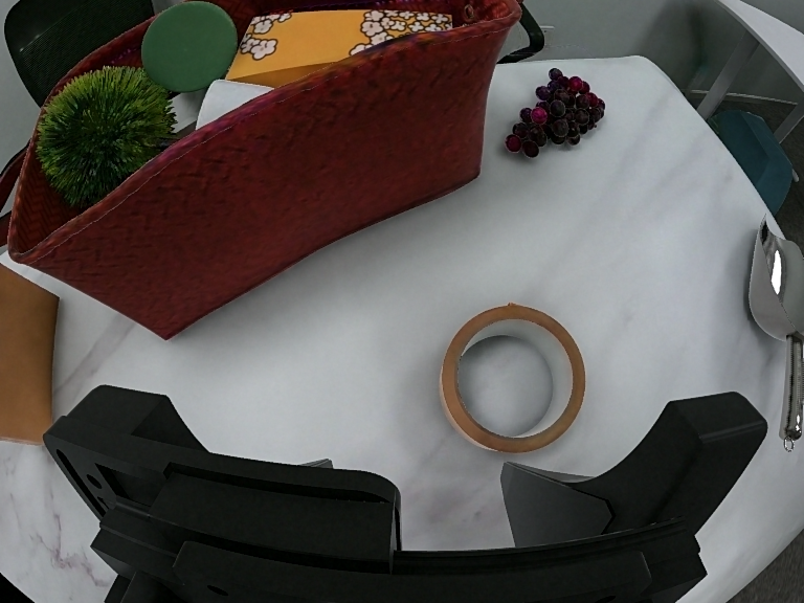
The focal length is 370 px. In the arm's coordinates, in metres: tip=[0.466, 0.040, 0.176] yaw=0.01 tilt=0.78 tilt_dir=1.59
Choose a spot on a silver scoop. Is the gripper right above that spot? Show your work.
Silver scoop: at (768, 275)
Spot straight below the gripper: (418, 458)
Offset right in the picture ≈ 0.310 m
Offset up in the picture ≈ 0.120 m
Picture right, in the arm's axes = (cos(yaw), sin(yaw)) = (cos(0.01), sin(0.01)) = (1.000, 0.010)
Picture up, in the arm's axes = (-sin(yaw), cos(yaw)) = (-0.010, 1.000)
Move = offset right * picture right + offset up * picture up = 0.310 * (1.000, 0.010) + 0.120 * (-0.010, 1.000) = (0.309, 0.123) m
Target = tip + move = (0.466, 0.040) + (0.309, 0.123) = (0.775, 0.163) m
Length of the move = sqrt(0.309^2 + 0.123^2) = 0.333 m
Lined up (within 0.02 m)? 0.333 >= 0.02, so no
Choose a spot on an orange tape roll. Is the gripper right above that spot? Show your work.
Orange tape roll: at (567, 359)
Spot straight below the gripper: (418, 458)
Offset right in the picture ≈ 0.098 m
Offset up in the picture ≈ 0.062 m
Picture right, in the arm's axes = (cos(yaw), sin(yaw)) = (cos(0.01), sin(0.01)) = (1.000, 0.010)
Picture up, in the arm's axes = (-sin(yaw), cos(yaw)) = (-0.010, 1.000)
Move = offset right * picture right + offset up * picture up = 0.098 * (1.000, 0.010) + 0.062 * (-0.010, 1.000) = (0.097, 0.063) m
Target = tip + move = (0.466, 0.040) + (0.097, 0.063) = (0.563, 0.103) m
Length of the move = sqrt(0.097^2 + 0.063^2) = 0.116 m
Lined up (within 0.02 m)? 0.116 >= 0.02, so no
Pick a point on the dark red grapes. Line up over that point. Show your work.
Dark red grapes: at (563, 113)
Spot straight below the gripper: (418, 458)
Offset right in the picture ≈ 0.140 m
Offset up in the picture ≈ 0.298 m
Picture right, in the arm's axes = (cos(yaw), sin(yaw)) = (cos(0.01), sin(0.01)) = (1.000, 0.010)
Picture up, in the arm's axes = (-sin(yaw), cos(yaw)) = (-0.010, 1.000)
Move = offset right * picture right + offset up * picture up = 0.140 * (1.000, 0.010) + 0.298 * (-0.010, 1.000) = (0.137, 0.299) m
Target = tip + move = (0.466, 0.040) + (0.137, 0.299) = (0.603, 0.339) m
Length of the move = sqrt(0.137^2 + 0.299^2) = 0.329 m
Lined up to begin with (within 0.02 m)? 0.329 >= 0.02, so no
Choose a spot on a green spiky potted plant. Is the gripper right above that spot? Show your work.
Green spiky potted plant: at (109, 123)
Spot straight below the gripper: (418, 458)
Offset right in the picture ≈ -0.210 m
Offset up in the picture ≈ 0.189 m
Picture right, in the arm's axes = (cos(yaw), sin(yaw)) = (cos(0.01), sin(0.01)) = (1.000, 0.010)
Picture up, in the arm's axes = (-sin(yaw), cos(yaw)) = (-0.010, 1.000)
Move = offset right * picture right + offset up * picture up = -0.210 * (1.000, 0.010) + 0.189 * (-0.010, 1.000) = (-0.212, 0.187) m
Target = tip + move = (0.466, 0.040) + (-0.212, 0.187) = (0.254, 0.227) m
Length of the move = sqrt((-0.212)^2 + 0.187^2) = 0.283 m
Lined up (within 0.02 m)? 0.283 >= 0.02, so no
